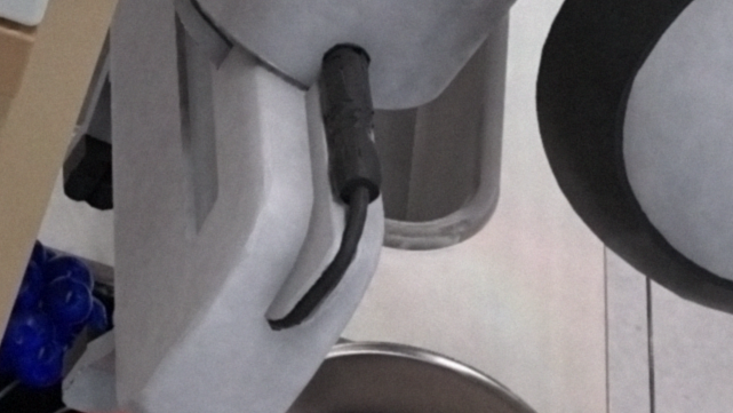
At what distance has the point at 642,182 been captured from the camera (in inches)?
18.33

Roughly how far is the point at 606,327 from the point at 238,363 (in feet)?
0.861

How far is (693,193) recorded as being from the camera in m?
0.460

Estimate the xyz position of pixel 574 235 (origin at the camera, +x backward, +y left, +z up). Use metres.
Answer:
(-0.824, -0.072, -0.010)

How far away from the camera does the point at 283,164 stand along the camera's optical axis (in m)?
0.547

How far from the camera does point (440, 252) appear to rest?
2.601 ft

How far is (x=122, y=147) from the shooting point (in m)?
0.627

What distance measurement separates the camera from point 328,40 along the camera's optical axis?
1.844ft

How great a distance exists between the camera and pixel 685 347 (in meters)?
1.647

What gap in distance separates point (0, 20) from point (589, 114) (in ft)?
0.668

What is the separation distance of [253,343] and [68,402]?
0.324 ft

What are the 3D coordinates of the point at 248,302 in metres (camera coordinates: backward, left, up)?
(-0.545, 0.027, -0.022)

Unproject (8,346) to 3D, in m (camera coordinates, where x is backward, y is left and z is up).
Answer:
(-0.664, 0.100, -0.039)

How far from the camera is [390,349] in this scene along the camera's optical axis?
695mm

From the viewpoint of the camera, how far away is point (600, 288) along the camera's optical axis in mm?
807

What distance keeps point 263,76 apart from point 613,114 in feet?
0.419

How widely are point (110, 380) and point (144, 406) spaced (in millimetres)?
70
